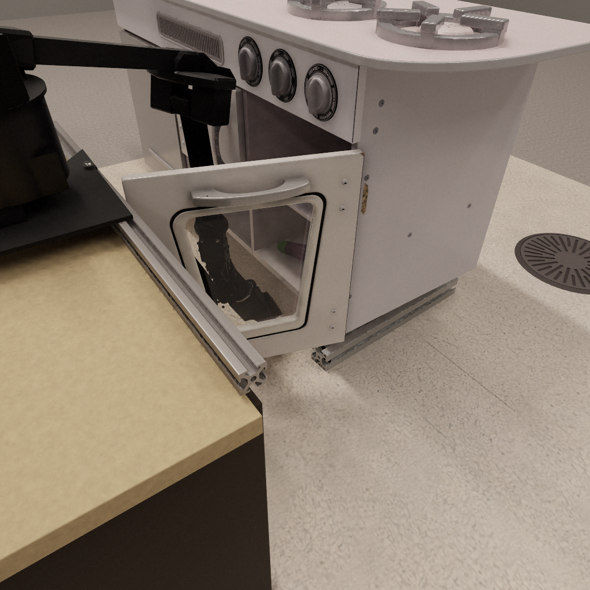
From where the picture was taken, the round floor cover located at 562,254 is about 106.9 centimetres away.
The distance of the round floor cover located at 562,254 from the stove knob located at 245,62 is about 81.9 centimetres.
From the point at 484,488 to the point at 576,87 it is 205.2 centimetres.
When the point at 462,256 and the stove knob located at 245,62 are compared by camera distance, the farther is the point at 462,256.
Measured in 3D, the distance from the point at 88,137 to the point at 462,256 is 129.6 centimetres.
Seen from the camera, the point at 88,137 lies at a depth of 156.9 centimetres.
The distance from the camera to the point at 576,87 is 206.0 centimetres.
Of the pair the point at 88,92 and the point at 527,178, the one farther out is the point at 88,92.
